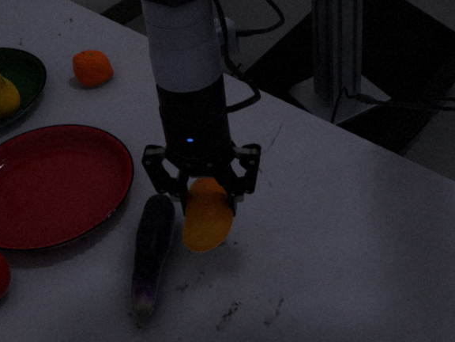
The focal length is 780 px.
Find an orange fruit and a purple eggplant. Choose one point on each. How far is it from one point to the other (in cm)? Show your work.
Orange fruit: pixel (90, 70), depth ≈ 126.3 cm
Purple eggplant: pixel (149, 263), depth ≈ 95.2 cm
Difference in the image plane ≈ 30.2 cm
Depth difference = 126.3 − 95.2 = 31.1 cm
Total distance = √(difference in the image plane² + depth difference²) = √(30.2² + 31.1²) = 43.4 cm
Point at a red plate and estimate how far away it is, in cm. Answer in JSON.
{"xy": [87, 181], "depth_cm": 110.8}
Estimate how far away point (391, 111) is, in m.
1.789
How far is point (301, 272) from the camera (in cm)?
95.4
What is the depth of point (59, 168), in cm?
113.6
